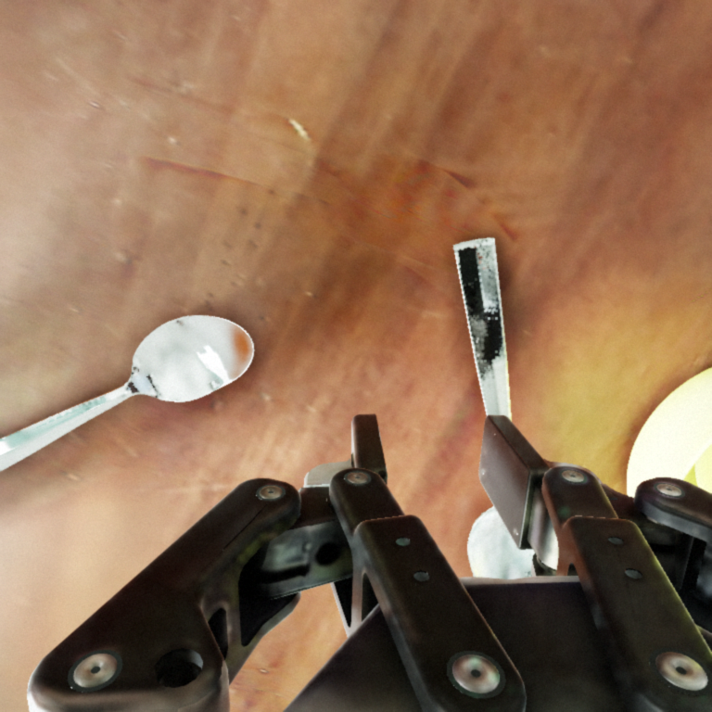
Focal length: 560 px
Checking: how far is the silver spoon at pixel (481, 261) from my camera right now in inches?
7.9
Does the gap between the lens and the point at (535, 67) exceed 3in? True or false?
true
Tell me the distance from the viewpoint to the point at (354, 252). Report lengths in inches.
8.0
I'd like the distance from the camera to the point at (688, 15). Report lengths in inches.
7.2
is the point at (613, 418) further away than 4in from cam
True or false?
true
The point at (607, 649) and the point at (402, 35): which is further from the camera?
point at (402, 35)
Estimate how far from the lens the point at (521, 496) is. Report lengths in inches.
5.4
